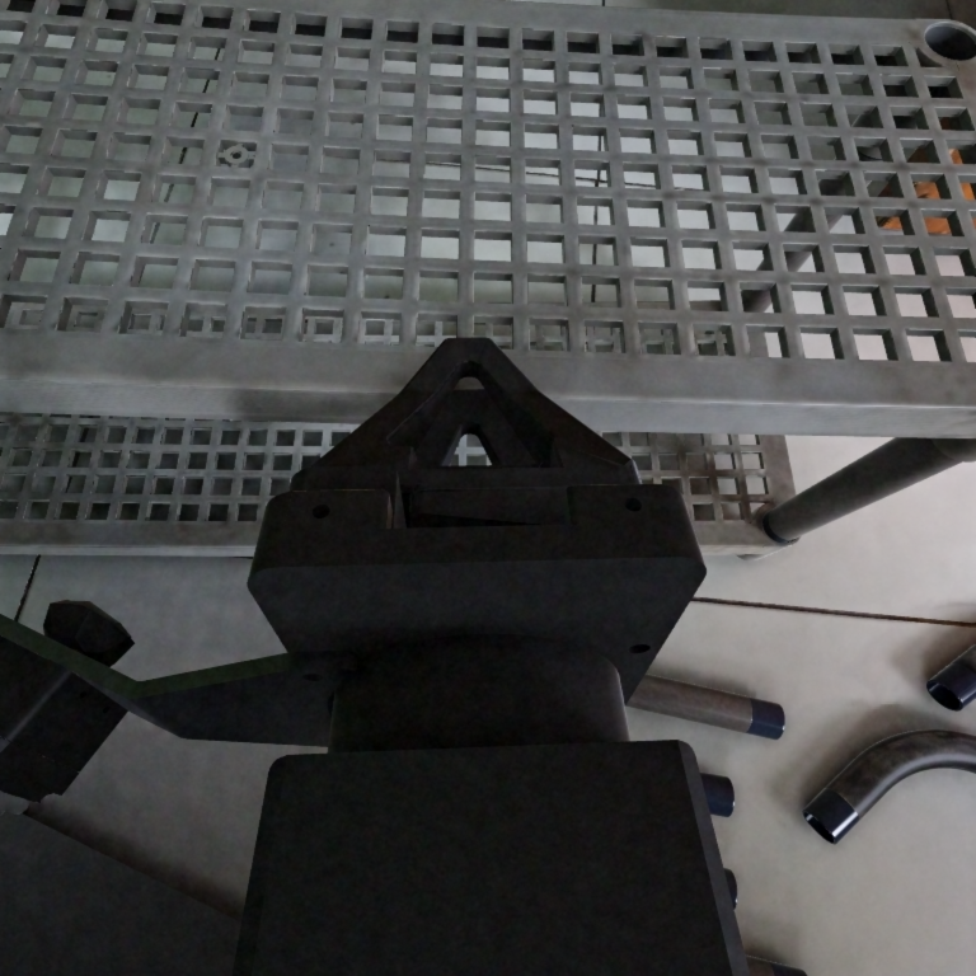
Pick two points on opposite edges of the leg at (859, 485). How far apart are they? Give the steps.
Physical size ≈ 2.5 cm
Opposite edges: (849, 464), (868, 505)
Size in the image = √((868 - 849)² + (505 - 464)²) = 45 px
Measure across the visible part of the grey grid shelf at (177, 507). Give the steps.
Physical size ≈ 9.8 cm
Opposite edges: (176, 555), (180, 420)
Size in the image = √((180 - 176)² + (555 - 420)²) = 135 px
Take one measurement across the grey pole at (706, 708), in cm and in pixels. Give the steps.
Physical size ≈ 2.4 cm
Opposite edges: (703, 724), (711, 688)
Size in the image = √((711 - 703)² + (724 - 688)²) = 37 px
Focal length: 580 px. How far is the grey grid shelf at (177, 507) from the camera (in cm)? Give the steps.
Depth = focal length × physical size / size in the image = 580 × 9.8 / 135 = 42.1 cm
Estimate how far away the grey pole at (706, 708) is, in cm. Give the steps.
Depth = focal length × physical size / size in the image = 580 × 2.4 / 37 = 37.6 cm
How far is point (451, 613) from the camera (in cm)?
8.9
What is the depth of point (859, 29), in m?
0.266
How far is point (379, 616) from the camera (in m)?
0.089
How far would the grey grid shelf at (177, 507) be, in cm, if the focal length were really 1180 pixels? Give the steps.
Depth = focal length × physical size / size in the image = 1180 × 9.8 / 135 = 85.7 cm
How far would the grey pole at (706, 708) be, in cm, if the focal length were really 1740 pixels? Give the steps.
Depth = focal length × physical size / size in the image = 1740 × 2.4 / 37 = 112.9 cm
